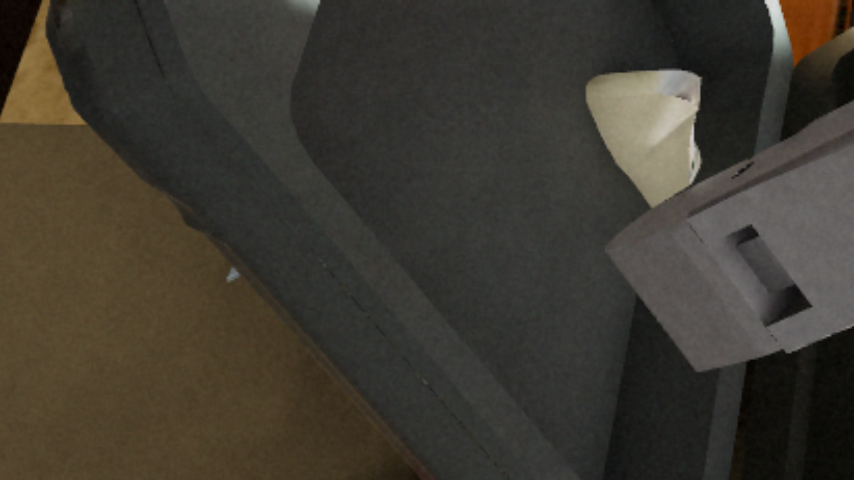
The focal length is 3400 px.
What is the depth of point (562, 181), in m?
1.005
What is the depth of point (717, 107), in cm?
108.3
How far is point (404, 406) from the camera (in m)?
0.853
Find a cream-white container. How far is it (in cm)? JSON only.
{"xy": [645, 109], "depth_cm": 103.2}
